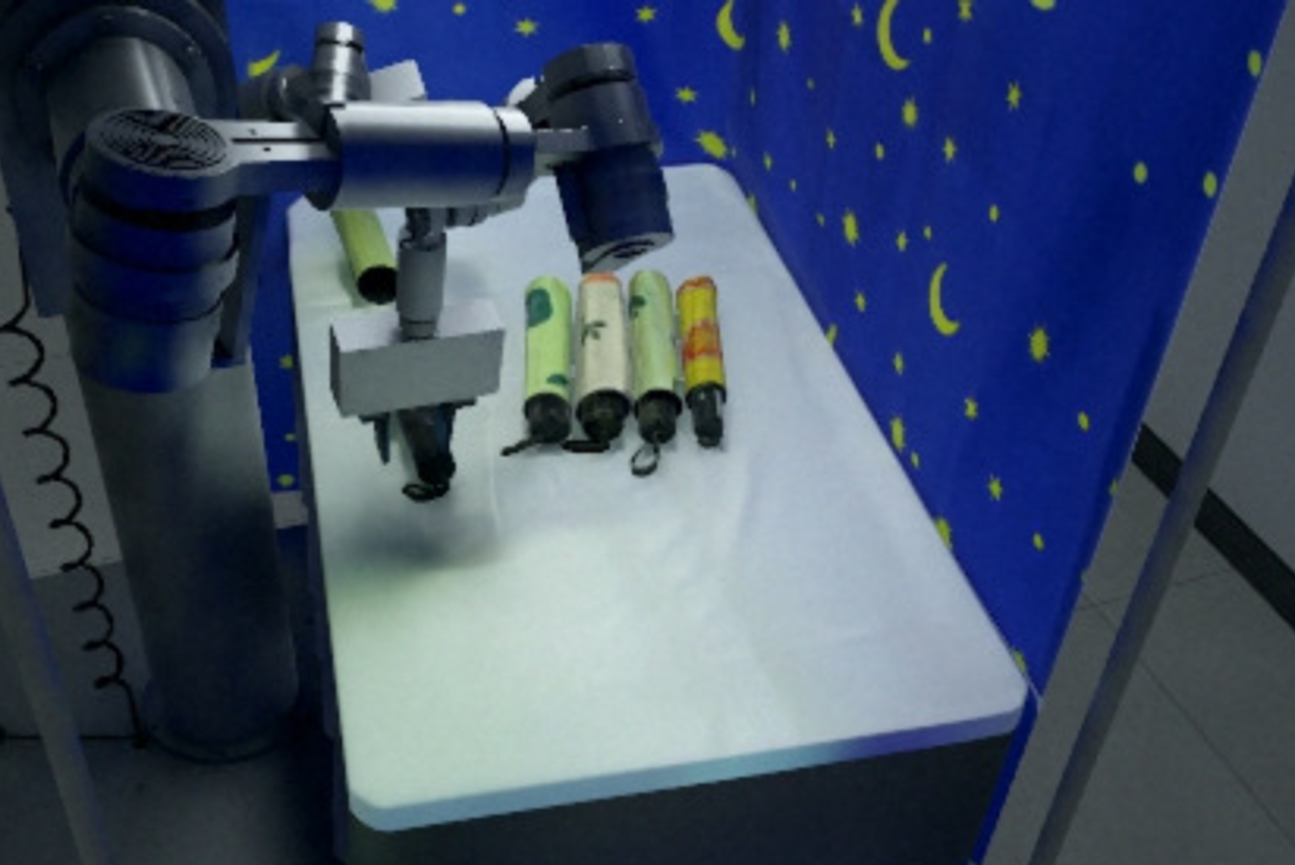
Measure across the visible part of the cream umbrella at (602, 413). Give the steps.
Actual span ≈ 7.4 cm
Endpoints: (583, 452), (615, 390)
Apparent span = √((615 - 583)² + (452 - 390)²) = 70 px
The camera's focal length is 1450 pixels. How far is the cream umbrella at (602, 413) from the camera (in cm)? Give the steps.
Distance from the camera = focal length × actual span / apparent span = 1450 × 7.4 / 70 = 153.3 cm
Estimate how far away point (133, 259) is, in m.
0.815
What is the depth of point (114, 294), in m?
0.824
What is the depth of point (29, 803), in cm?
154.4
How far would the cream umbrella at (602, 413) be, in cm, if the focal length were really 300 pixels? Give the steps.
Distance from the camera = focal length × actual span / apparent span = 300 × 7.4 / 70 = 31.7 cm
